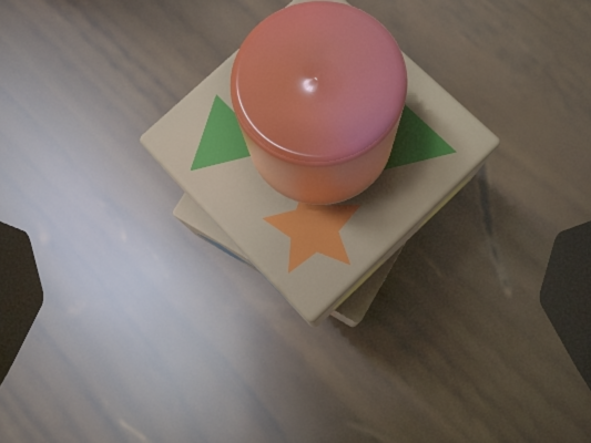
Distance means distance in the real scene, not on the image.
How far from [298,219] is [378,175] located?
0.055 ft

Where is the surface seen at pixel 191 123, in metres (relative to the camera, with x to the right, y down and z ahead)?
(-0.020, -0.019, 0.119)

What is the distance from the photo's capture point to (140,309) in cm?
16.2

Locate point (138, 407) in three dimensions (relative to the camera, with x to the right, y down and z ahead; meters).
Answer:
(-0.040, 0.047, 0.157)

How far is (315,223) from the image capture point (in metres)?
0.114

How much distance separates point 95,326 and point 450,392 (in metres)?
0.092

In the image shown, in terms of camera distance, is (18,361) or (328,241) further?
(18,361)

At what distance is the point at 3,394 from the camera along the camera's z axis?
15.9cm

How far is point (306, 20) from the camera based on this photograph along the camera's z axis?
0.095m

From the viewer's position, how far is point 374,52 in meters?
0.093

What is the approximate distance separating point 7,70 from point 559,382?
6.75 inches

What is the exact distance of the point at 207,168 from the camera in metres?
0.117

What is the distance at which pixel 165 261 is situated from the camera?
6.46 inches

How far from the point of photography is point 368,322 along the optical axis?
158 millimetres

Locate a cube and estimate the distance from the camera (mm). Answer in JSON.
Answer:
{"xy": [196, 138], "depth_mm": 118}

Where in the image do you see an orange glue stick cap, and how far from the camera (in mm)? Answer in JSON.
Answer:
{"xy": [319, 70], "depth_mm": 93}

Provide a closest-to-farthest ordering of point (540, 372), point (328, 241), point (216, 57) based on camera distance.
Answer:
point (328, 241), point (540, 372), point (216, 57)

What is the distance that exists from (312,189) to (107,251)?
0.082 m

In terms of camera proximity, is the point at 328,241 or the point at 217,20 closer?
the point at 328,241
